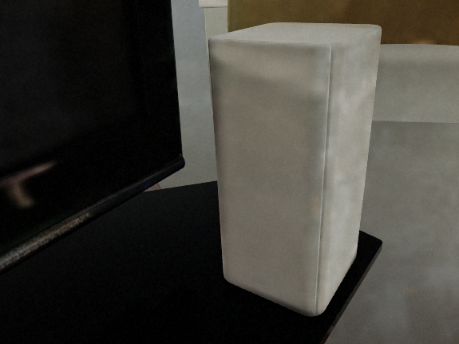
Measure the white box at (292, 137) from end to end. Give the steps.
Actual size ~ 21.9 cm
Endpoints: (289, 308), (295, 22)
Size in pixels = sqrt((295 - 289)**2 + (308 - 22)**2) = 286 px
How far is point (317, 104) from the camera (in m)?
0.241
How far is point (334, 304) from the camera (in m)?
0.326
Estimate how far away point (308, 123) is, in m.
0.248
